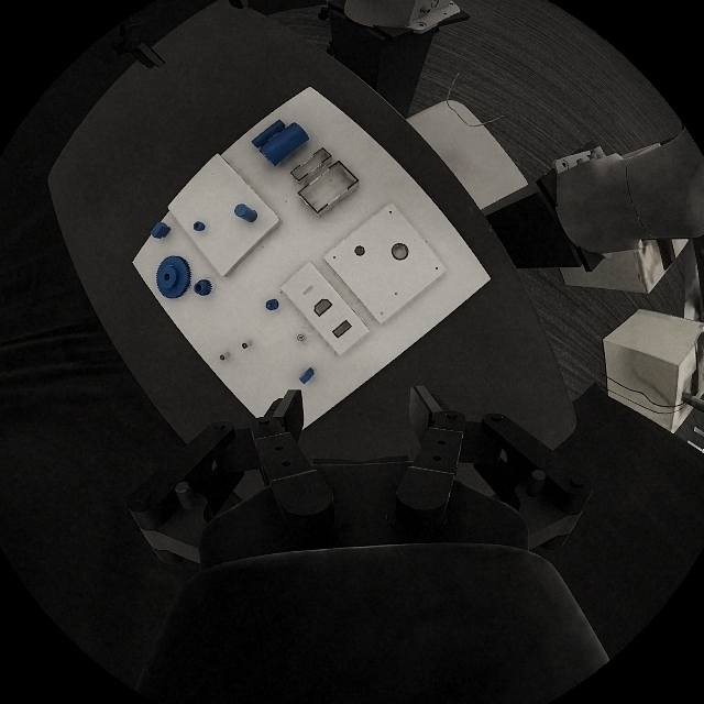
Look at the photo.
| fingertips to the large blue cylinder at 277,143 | 9 centimeters to the left, 25 centimeters up and 18 centimeters forward |
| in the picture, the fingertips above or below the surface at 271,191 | below |
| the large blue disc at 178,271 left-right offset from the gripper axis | 24 centimeters to the left |
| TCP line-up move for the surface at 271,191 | 11 centimeters to the left and 20 centimeters up |
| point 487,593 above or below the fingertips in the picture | below |
